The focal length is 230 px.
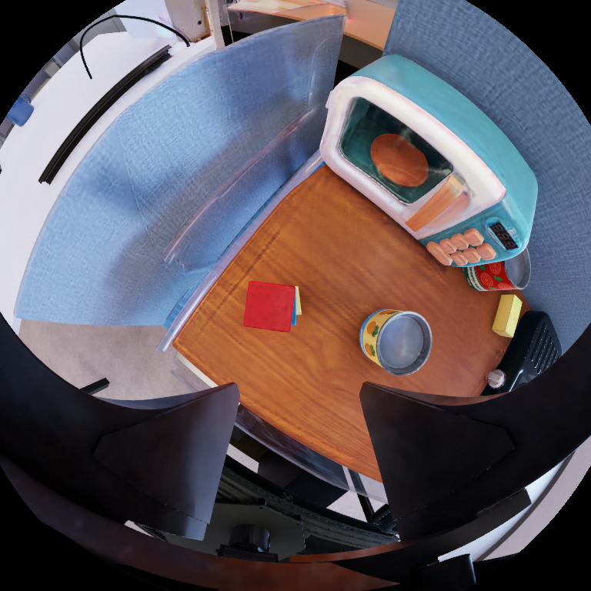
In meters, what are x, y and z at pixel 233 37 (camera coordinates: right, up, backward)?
(-0.199, 0.829, -0.402)

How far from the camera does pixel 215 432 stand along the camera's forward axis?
0.076 m

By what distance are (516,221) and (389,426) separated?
183 millimetres

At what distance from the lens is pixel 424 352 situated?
0.704 ft

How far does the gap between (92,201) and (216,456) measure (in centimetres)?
29.5

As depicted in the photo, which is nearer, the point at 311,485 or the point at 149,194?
the point at 149,194

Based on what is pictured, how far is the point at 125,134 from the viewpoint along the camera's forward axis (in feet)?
0.558

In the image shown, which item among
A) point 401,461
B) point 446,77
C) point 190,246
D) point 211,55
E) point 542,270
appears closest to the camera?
point 401,461

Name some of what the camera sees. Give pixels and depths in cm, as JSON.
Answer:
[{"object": "yellow rectangular block", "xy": [503, 328], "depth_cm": 24.7}, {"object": "red cube", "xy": [276, 311], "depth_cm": 14.4}]

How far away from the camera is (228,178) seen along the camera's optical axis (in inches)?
14.06

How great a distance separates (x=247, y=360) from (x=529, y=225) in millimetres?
317

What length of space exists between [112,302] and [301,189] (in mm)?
350

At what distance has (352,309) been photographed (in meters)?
0.265

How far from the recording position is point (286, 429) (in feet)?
0.857

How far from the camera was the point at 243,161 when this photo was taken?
35.3 cm

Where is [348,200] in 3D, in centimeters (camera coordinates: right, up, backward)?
(6.5, 11.6, -26.6)

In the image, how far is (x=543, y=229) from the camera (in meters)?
0.168

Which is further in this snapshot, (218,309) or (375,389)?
(218,309)
